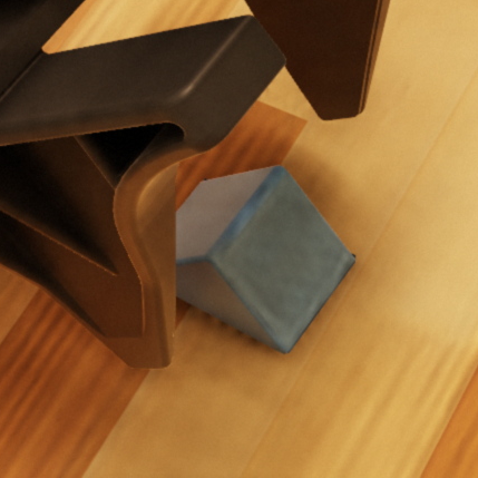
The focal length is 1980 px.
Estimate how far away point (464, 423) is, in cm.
40.6
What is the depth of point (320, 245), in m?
0.423
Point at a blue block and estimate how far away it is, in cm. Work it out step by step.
Pixel: (260, 253)
Endpoints: (186, 199), (326, 301)
Apparent size = √((326 - 186)² + (301 - 199)²) = 173 px
Physical size ≈ 3.9 cm
Depth = focal length × physical size / apparent size = 1980 × 3.9 / 173 = 44.6 cm
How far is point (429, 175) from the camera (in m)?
0.444
